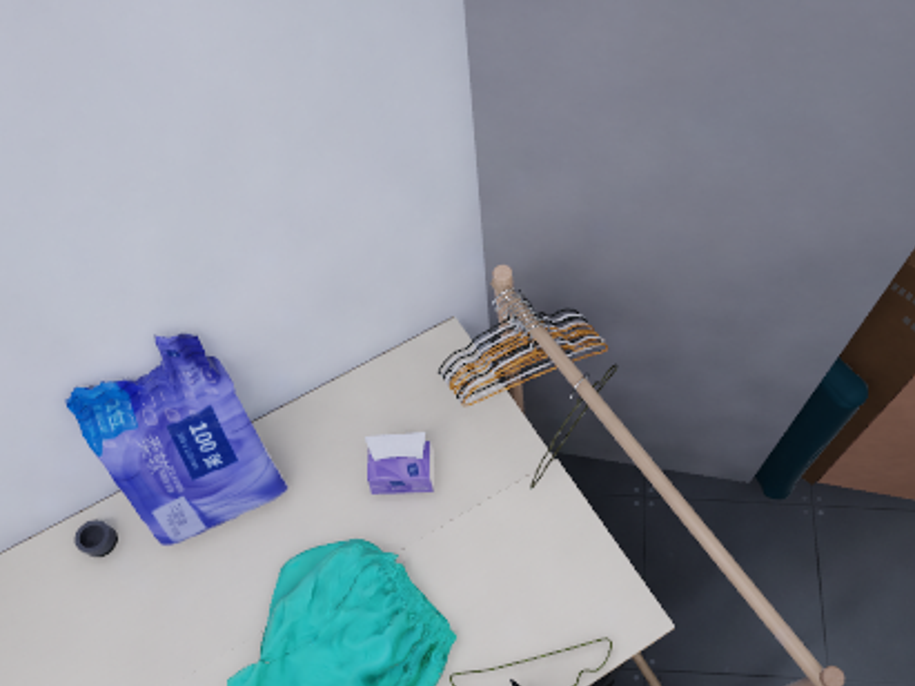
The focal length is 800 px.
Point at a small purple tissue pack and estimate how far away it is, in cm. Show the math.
Pixel: (401, 468)
Edges: (367, 465), (433, 462)
Span in the image = √((433 - 367)² + (465 - 462)²) = 66 px
Real span ≈ 12.5 cm
Distance from the camera = focal length × real span / span in the image = 800 × 12.5 / 66 = 151.5 cm
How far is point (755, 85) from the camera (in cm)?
114.5
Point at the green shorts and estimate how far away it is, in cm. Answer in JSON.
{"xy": [357, 682], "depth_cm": 139.5}
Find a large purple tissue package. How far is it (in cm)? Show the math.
Pixel: (205, 475)
Edges: (109, 473), (240, 403)
Span in the image = √((240 - 109)² + (473 - 403)²) = 149 px
Real span ≈ 24.2 cm
Distance from the camera = focal length × real span / span in the image = 800 × 24.2 / 149 = 129.9 cm
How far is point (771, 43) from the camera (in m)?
1.080
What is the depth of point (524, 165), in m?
1.367
